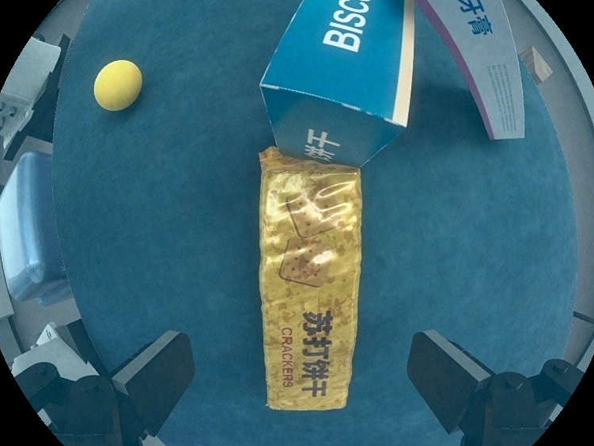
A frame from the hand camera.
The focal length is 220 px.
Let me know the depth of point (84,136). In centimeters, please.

15.4 centimeters

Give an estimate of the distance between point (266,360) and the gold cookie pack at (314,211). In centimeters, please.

9.4 centimeters

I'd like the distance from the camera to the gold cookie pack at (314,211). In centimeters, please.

11.6 centimeters

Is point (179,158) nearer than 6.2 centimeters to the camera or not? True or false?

False

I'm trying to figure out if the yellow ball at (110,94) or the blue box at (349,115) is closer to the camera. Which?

The blue box

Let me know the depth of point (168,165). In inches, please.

6.0 inches

